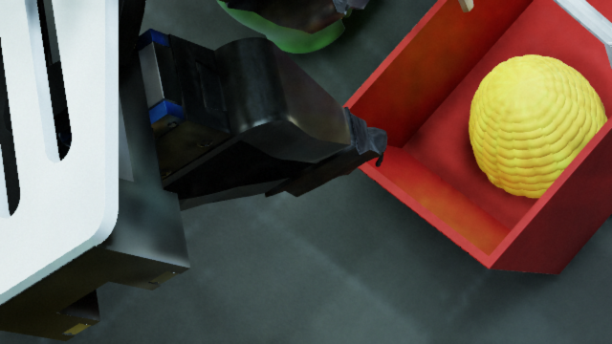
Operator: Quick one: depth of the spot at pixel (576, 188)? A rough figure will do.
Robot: ~41 cm
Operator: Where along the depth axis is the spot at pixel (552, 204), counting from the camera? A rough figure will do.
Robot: ~41 cm
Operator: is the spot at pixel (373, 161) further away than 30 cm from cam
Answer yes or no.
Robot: yes
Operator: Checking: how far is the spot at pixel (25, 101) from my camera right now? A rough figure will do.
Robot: ~28 cm
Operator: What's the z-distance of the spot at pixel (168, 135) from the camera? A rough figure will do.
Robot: ~30 cm
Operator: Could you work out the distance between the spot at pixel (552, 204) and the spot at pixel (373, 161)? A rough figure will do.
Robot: ~5 cm
